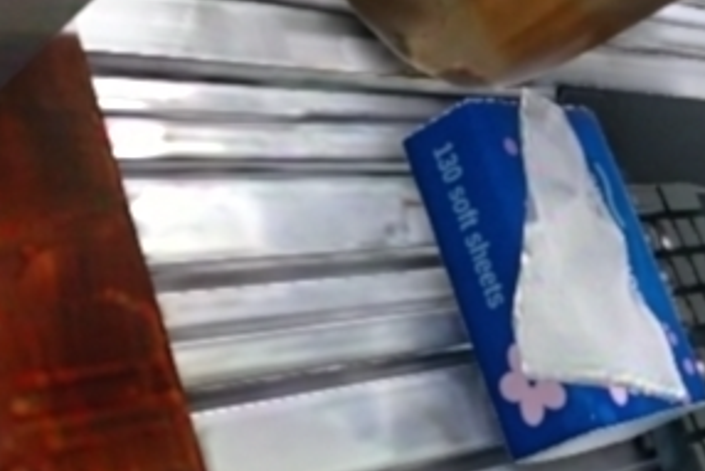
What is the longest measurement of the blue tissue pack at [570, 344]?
13.8 cm.
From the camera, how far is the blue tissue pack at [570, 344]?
39.6 cm.
